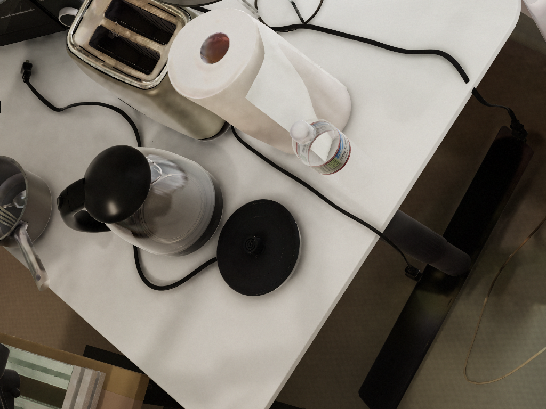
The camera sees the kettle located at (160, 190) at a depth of 1.4 metres.
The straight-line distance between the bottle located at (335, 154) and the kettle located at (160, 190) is 0.3 metres.
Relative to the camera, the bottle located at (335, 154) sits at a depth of 1.3 metres.
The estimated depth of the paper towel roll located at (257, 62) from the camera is 1.2 metres.
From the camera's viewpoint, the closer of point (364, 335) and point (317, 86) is point (317, 86).
